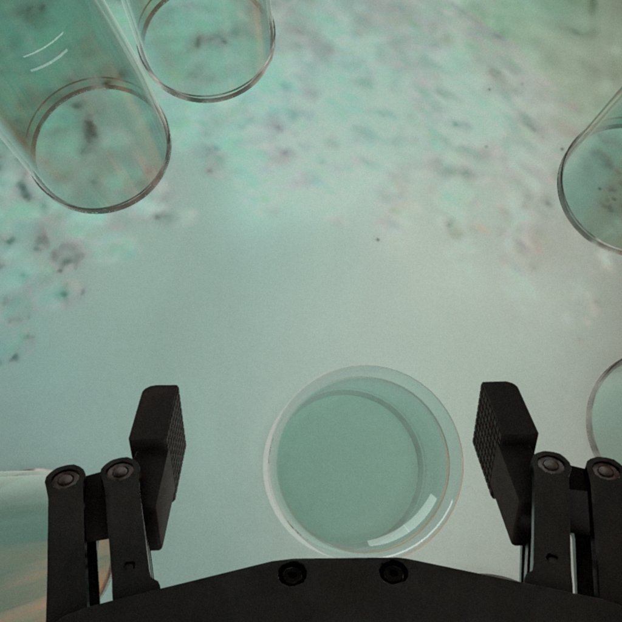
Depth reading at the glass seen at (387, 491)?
Roughly 184mm.

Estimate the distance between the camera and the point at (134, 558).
Somewhere near 120mm.

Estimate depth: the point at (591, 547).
The point at (591, 547) sits about 124mm away.

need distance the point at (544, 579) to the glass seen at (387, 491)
71mm or so.

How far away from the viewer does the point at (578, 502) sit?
138mm.

